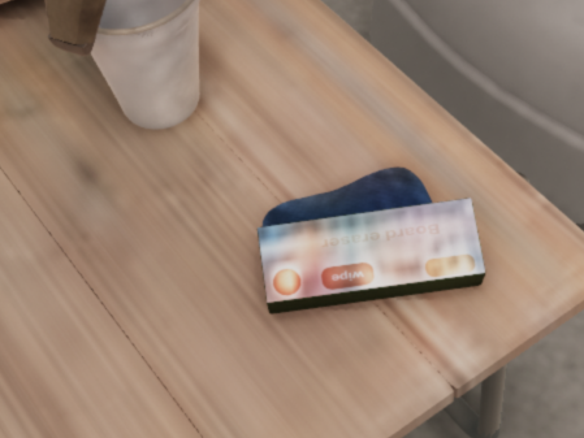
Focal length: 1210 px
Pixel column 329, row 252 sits 80.3 cm from the camera.
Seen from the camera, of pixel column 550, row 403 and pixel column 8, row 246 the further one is pixel column 550, row 403.
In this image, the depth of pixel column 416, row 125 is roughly 91.2 cm.
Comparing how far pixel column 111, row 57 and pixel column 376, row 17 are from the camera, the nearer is pixel column 111, row 57.
